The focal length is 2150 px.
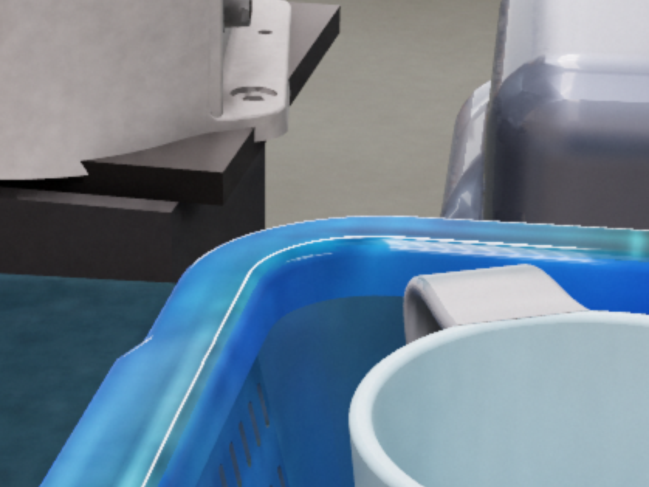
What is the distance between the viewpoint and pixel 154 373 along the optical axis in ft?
1.16

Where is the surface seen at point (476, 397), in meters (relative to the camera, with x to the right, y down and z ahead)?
(0.026, 0.026, 0.365)

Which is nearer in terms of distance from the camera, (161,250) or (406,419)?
(406,419)

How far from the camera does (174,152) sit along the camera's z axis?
723 mm

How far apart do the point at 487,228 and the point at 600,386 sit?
5.2cm

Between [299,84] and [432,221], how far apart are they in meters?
0.41

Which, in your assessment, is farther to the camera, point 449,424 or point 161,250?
point 161,250

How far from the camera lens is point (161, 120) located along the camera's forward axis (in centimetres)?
72.8

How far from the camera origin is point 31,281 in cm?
64.6

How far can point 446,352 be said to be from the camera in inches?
14.11

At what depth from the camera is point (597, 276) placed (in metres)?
0.40

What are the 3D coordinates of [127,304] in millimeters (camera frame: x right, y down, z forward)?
(-58, 18, 630)

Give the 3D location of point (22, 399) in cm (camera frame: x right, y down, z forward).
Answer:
(-8.1, 4.1, 57.2)

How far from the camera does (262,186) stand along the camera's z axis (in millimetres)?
842

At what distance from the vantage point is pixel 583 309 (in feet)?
1.21

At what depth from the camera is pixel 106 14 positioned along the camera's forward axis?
0.71 metres

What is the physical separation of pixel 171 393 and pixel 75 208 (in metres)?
0.37

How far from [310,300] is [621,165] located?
39.5 cm

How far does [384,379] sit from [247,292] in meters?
0.05
